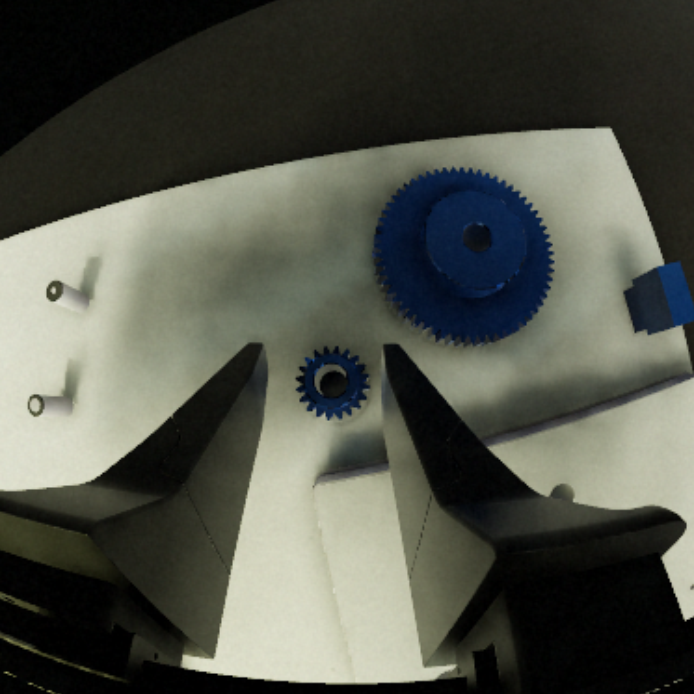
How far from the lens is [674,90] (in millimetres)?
170

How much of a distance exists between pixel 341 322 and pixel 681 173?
17.9 centimetres

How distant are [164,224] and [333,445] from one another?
10.0 centimetres

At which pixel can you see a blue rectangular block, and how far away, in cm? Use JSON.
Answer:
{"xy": [653, 293], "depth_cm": 12.7}

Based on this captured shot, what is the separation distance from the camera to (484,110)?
0.544 ft

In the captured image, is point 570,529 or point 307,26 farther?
point 307,26

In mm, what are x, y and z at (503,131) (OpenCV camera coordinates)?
(66, -89, 164)

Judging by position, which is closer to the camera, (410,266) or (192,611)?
(192,611)

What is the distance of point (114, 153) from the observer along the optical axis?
16.4 cm

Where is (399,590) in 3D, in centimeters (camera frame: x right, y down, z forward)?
(1.5, 7.4, 12.2)

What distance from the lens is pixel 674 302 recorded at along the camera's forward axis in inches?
4.75

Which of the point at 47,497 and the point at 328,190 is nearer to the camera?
the point at 47,497

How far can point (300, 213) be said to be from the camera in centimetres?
15.3

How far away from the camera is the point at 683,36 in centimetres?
17.7

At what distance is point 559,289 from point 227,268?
11.8 cm

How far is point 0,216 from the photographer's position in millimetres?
162

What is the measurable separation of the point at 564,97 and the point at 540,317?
0.111m

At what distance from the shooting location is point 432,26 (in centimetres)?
17.3
